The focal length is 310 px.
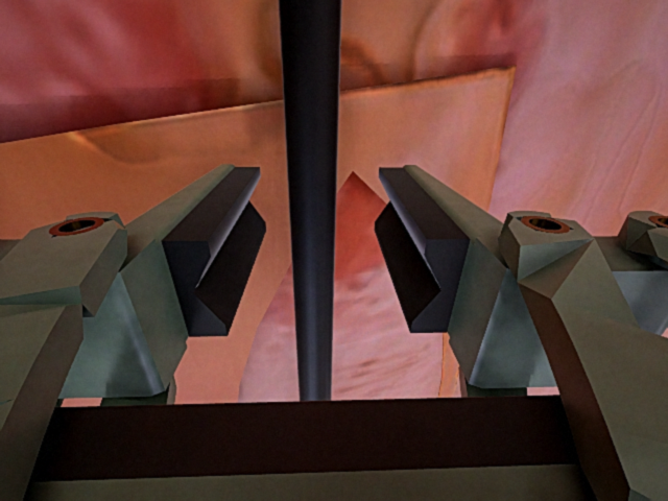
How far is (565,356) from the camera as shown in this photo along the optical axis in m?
0.025

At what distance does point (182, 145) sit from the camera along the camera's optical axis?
0.104 meters

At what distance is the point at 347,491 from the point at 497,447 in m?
0.011

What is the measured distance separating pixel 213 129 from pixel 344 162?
0.049m

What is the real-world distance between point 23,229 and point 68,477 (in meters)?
0.123

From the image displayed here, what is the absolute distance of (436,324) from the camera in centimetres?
6.1

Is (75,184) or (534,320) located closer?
(534,320)

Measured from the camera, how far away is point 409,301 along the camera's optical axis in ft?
0.213

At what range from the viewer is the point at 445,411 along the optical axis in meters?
0.024

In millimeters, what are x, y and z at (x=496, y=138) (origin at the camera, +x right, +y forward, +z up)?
(73, 139, 51)

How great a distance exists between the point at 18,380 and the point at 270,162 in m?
0.103

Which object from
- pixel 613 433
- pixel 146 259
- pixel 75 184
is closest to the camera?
pixel 613 433

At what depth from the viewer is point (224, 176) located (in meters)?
0.084

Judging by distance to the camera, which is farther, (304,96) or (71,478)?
(304,96)

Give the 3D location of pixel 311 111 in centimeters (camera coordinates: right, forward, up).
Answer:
(-0.7, 8.9, 4.0)

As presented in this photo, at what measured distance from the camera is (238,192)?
0.238 feet

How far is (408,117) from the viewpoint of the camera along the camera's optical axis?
12.2 centimetres
